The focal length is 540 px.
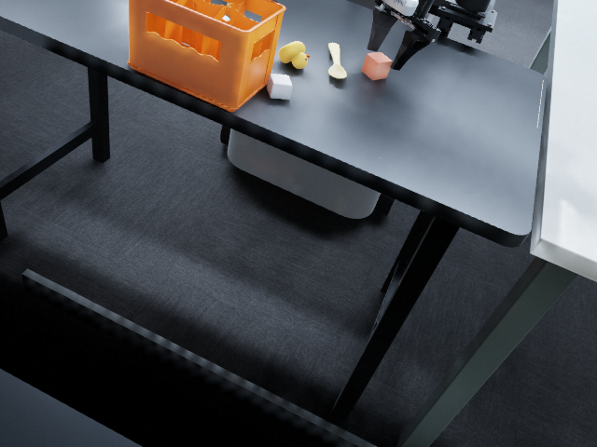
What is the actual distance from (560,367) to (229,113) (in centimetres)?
127.0

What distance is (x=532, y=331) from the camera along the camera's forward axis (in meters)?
1.618

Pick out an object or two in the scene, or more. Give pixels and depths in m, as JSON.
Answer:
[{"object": "orange container", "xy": [235, 60], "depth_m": 0.738}, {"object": "salmon orange block", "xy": [380, 71], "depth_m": 0.962}, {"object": "white block", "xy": [284, 84], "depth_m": 0.838}, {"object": "yellow spoon", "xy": [334, 48], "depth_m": 1.013}, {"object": "yellow rubber duck", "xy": [299, 56], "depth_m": 0.919}]

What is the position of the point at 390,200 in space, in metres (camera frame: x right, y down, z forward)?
(0.304, -0.076, 1.772)

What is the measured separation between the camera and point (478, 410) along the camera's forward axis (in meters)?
1.377

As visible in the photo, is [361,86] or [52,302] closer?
[361,86]

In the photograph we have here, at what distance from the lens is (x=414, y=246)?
4.760 ft

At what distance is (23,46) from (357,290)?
1674 mm

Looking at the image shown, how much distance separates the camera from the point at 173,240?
5.153ft

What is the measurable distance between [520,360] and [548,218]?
0.908m

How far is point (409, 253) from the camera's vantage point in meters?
1.472

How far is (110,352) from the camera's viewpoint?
50.12 inches

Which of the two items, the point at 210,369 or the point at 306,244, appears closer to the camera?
the point at 210,369

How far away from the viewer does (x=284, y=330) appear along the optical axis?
142.7cm

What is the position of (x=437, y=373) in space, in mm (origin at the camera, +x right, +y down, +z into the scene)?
(372, 402, 1431)

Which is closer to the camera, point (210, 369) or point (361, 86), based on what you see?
point (361, 86)

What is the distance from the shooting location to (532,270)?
83.7 centimetres

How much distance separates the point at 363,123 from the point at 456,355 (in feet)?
2.924
